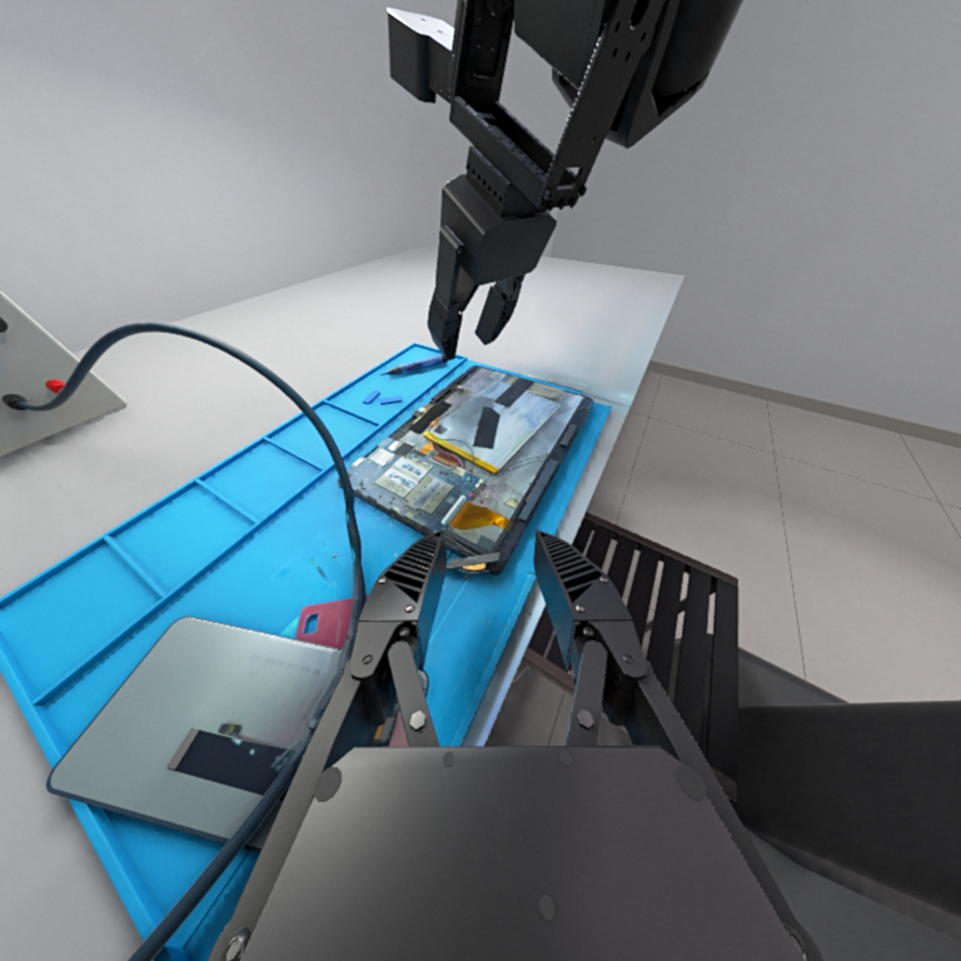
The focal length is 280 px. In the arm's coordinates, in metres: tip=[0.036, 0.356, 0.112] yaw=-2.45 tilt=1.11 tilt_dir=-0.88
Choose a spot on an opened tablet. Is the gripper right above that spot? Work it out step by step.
Opened tablet: at (469, 513)
Spot straight below the gripper: (489, 560)
Error right in the image ≈ -0.014 m
Error up in the image ≈ 0.041 m
Image right, in the arm's axes = (cos(yaw), sin(yaw)) = (cos(-2.45), sin(-2.45)) = (-0.770, -0.638)
Image up, in the arm's axes = (-sin(yaw), cos(yaw)) = (0.638, -0.770)
Move = error right × image right + error up × image up = -0.014 × (-0.770, -0.638) + 0.041 × (0.638, -0.770) = (0.037, -0.023) m
Goal = tip + move = (0.036, 0.356) + (0.037, -0.023) = (0.073, 0.333) m
Distance to move = √(0.037² + (-0.023)²) = 0.044 m
Lined up (within 0.02 m)? 0.044 ≥ 0.02, so no
